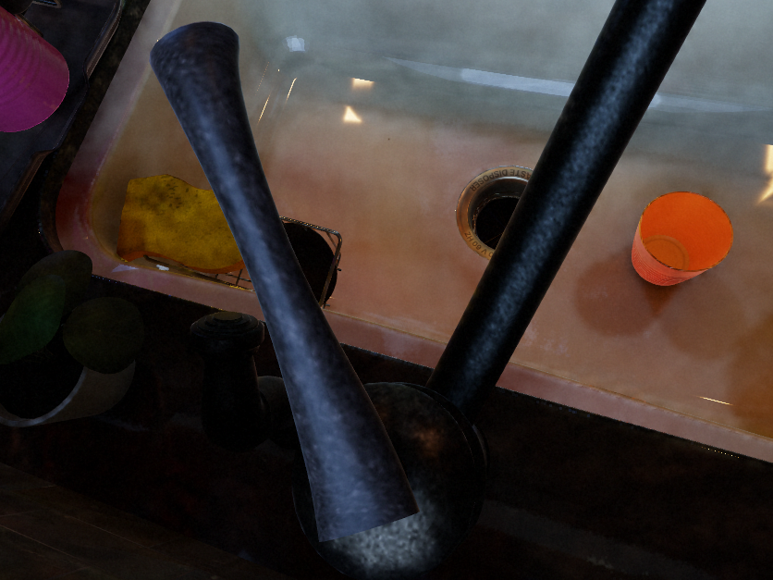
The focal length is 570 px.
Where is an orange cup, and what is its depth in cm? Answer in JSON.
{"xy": [676, 255], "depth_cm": 58.0}
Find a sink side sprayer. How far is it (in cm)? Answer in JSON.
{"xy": [234, 342], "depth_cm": 25.3}
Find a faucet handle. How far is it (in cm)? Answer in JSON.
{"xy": [184, 64], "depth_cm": 10.2}
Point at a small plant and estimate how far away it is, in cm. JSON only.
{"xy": [48, 381], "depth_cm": 34.8}
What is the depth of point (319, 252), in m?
0.505
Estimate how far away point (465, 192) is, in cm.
64.9
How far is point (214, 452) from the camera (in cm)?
37.2
